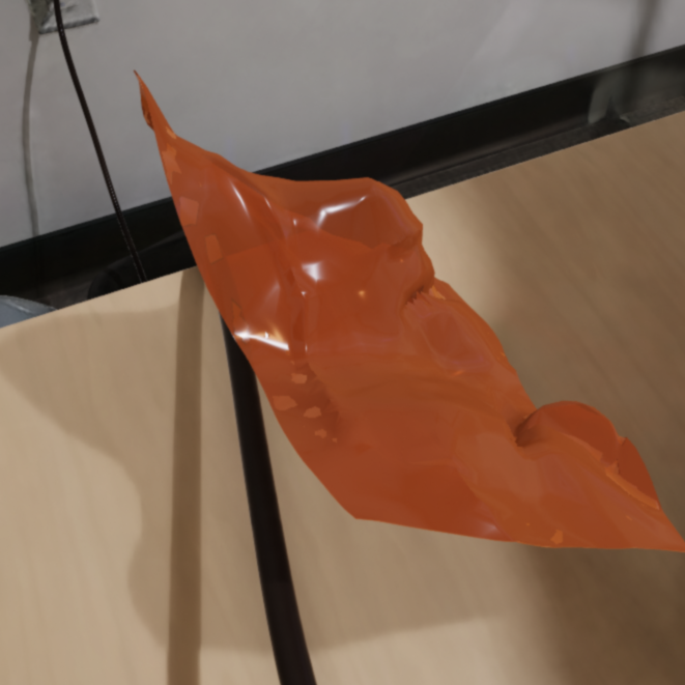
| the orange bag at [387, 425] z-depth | 15.8 centimeters |
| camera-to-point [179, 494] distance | 23.0 centimeters |
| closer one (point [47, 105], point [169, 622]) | point [169, 622] |
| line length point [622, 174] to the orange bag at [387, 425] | 18.4 centimeters |
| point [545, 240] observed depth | 28.2 centimeters |
